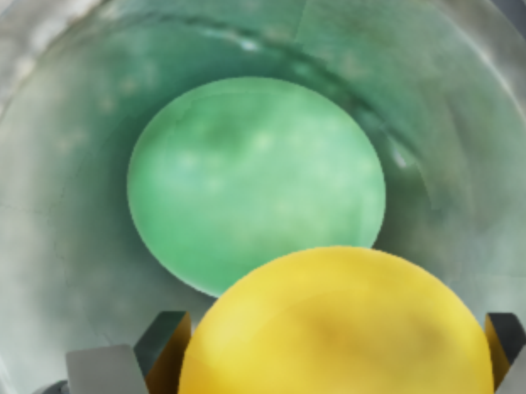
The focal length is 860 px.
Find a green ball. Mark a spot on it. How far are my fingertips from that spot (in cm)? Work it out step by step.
Where the fingertips would meet: at (339, 350), depth ≈ 17.9 cm
Green ball: at (254, 166), depth ≈ 21.0 cm
Forward = object depth - fingertip depth = 21.0 - 17.9 = 3.1 cm
Right of the fingertips ≈ -2.2 cm
Down from the fingertips ≈ -4.1 cm
Distance = √(forward² + right² + down²) = √(3.1² + (-2.2)² + (-4.1)²) = 5.6 cm
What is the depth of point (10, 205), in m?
0.22
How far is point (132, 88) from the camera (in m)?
0.24
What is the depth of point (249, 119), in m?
0.21
